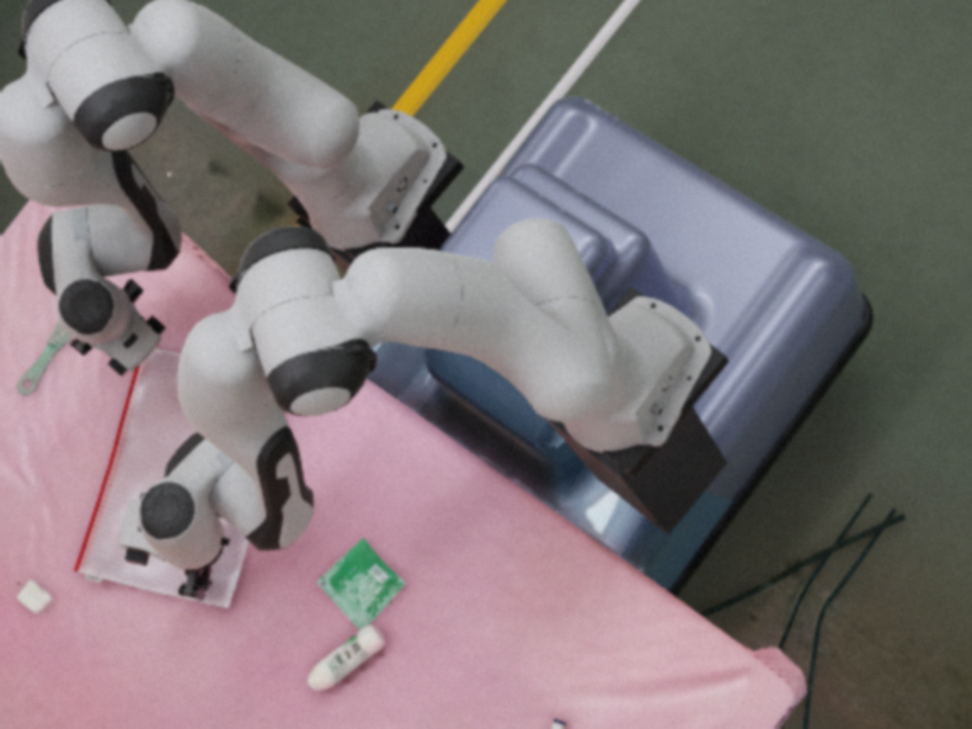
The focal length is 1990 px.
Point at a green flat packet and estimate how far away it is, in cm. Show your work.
Position in the image: (356, 590)
Opposite edges: (339, 560), (383, 607)
Span in pixels = √((383 − 339)² + (607 − 560)²) = 64 px
True span ≈ 9.2 cm
Depth = focal length × true span ÷ span in pixels = 1990 × 9.2 ÷ 64 = 286.1 cm
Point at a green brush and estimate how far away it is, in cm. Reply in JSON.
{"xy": [37, 369], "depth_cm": 294.3}
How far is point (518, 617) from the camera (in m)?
2.636
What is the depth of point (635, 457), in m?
2.644
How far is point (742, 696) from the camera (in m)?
2.527
